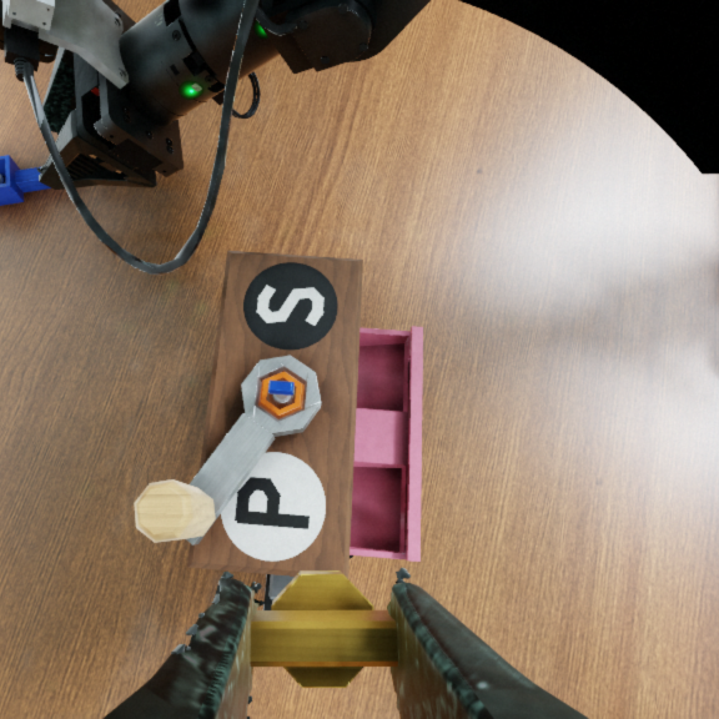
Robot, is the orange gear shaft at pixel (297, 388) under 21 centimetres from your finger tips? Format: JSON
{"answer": true}
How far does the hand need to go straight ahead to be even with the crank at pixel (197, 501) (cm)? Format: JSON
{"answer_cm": 5.7}
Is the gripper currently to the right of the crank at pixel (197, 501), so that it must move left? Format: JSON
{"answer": true}
